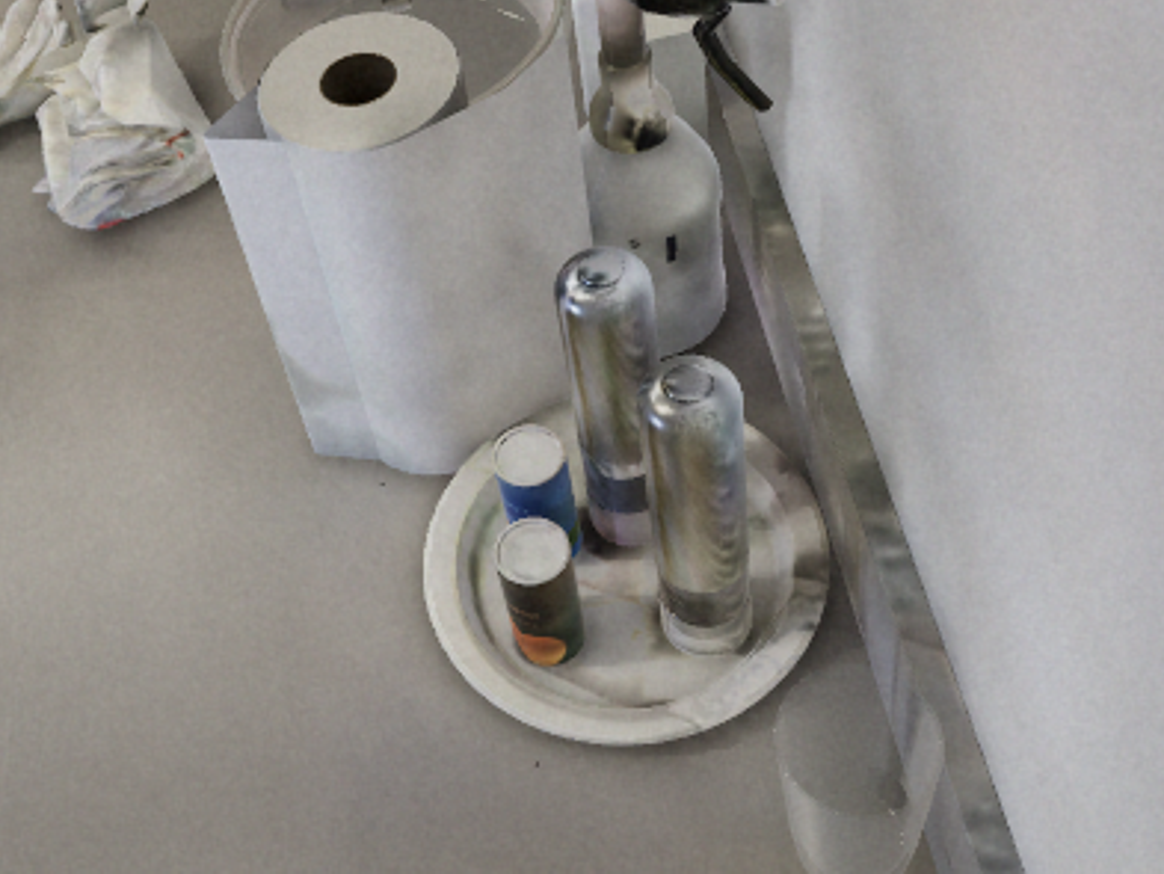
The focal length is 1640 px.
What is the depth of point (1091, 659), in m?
0.559
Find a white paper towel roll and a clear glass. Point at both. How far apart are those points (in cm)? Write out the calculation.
White paper towel roll: at (413, 223), depth ≈ 86.4 cm
Clear glass: at (845, 801), depth ≈ 83.4 cm
Offset in the image plane ≈ 36.7 cm
Depth offset = 86.4 - 83.4 = 3.0 cm
Total distance = √(offset in the image plane² + depth offset²) = √(36.7² + 3.0²) = 36.8 cm
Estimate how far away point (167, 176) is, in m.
1.214
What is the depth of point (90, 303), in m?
1.172
